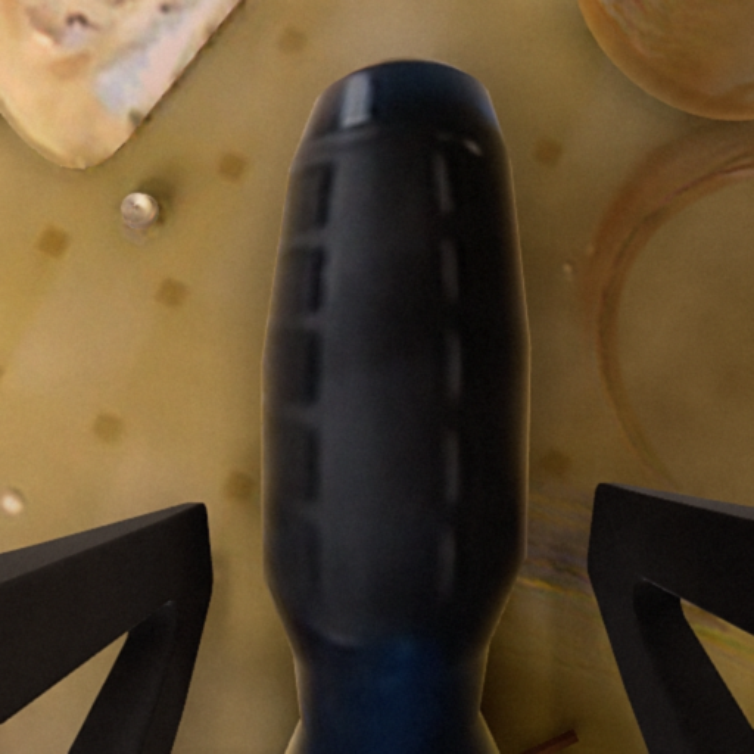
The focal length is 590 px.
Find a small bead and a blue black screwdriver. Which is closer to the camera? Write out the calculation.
Small bead: at (134, 215), depth ≈ 10.1 cm
Blue black screwdriver: at (426, 423), depth ≈ 6.6 cm
Compare the depths: 6.6 < 10.1
Closer: blue black screwdriver
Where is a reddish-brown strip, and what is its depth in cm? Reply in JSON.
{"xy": [548, 747], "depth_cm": 9.7}
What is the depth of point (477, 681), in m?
0.079
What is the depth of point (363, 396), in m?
0.066
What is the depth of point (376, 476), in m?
0.067
